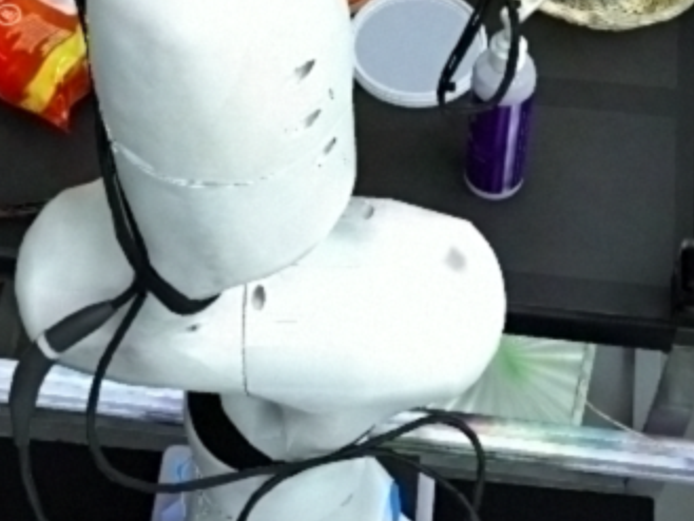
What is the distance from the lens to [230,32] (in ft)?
1.85

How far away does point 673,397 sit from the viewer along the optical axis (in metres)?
1.29

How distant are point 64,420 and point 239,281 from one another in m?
0.86

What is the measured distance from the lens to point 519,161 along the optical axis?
1.22 metres

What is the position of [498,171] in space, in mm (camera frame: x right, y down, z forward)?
(118, -69, 1219)

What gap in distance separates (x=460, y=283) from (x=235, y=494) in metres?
0.23

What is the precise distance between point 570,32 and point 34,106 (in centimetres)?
45.7

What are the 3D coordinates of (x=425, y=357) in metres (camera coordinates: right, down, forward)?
(0.039, 0.048, 0.780)

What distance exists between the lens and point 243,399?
2.938 feet

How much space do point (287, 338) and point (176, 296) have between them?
0.260ft

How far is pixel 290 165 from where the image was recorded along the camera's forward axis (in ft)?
2.08

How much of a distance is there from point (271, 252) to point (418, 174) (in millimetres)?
598

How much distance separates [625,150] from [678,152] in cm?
4.2

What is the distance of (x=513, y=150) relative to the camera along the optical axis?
119.8 centimetres

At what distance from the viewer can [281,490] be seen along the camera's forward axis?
0.91m

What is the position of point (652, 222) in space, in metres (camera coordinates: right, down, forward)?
(0.241, -0.030, 1.244)

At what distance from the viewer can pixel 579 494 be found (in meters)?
1.16

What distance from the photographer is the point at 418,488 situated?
114.3 cm
